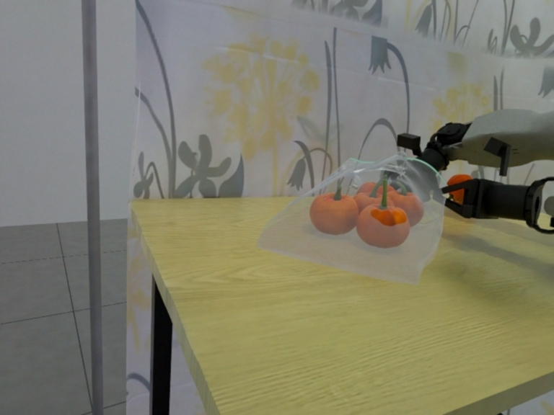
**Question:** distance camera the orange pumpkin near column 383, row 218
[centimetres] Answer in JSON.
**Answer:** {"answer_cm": 58.1}

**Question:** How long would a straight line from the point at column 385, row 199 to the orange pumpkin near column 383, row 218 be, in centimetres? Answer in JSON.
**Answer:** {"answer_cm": 4.2}

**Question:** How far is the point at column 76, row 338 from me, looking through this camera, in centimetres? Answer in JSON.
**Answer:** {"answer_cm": 146.8}

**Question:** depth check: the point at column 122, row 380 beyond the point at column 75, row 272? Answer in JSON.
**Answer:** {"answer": false}

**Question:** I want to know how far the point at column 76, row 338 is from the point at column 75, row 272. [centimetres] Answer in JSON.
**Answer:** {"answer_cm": 58.4}

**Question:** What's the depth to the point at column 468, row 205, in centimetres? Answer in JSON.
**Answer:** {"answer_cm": 63.6}

